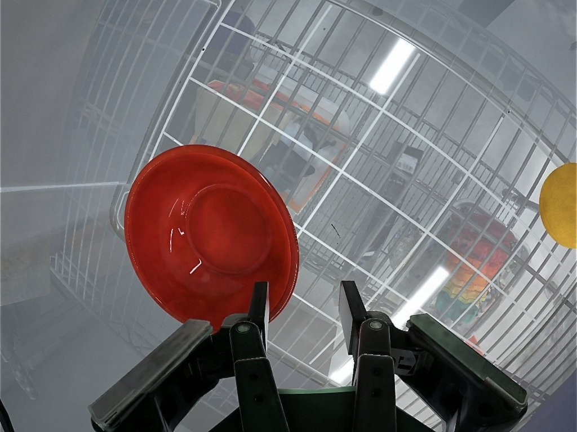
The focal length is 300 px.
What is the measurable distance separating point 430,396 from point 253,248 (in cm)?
19.9

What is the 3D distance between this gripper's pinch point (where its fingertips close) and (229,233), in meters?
0.131

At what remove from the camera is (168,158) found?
213mm

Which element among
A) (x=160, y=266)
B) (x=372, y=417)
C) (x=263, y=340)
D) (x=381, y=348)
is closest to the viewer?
(x=372, y=417)

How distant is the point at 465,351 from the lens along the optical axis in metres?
0.085

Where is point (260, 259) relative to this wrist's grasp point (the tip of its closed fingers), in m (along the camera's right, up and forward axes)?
(-0.034, 0.003, 0.110)

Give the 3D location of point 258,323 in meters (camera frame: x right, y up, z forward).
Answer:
(-0.013, -0.045, 0.120)

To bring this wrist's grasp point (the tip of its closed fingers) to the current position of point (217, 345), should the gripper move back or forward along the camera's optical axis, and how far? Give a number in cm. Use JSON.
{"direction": "back", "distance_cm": 5.0}

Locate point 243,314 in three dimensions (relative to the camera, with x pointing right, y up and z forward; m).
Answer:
(-0.020, -0.044, 0.129)

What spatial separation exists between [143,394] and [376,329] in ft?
0.286

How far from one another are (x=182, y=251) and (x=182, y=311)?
0.197 ft

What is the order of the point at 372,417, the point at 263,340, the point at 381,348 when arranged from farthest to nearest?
the point at 263,340, the point at 381,348, the point at 372,417

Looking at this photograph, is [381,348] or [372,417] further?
[381,348]

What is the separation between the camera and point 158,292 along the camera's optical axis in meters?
0.253

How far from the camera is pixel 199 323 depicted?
0.107 meters

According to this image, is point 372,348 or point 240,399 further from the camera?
point 372,348

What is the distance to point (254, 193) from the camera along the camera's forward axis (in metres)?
0.249

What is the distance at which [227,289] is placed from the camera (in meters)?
0.273

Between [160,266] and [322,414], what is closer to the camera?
[322,414]

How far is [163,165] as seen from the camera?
222mm

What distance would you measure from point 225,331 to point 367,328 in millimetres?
58

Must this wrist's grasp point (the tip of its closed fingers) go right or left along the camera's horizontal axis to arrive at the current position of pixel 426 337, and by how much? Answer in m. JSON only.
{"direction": "right", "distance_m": 0.043}

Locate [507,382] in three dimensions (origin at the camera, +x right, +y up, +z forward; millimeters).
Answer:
(70, -53, 67)

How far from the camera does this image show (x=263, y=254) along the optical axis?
0.267 m

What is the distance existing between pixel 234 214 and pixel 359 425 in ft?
0.720

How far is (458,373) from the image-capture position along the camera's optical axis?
0.081 m

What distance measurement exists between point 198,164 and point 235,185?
38 mm
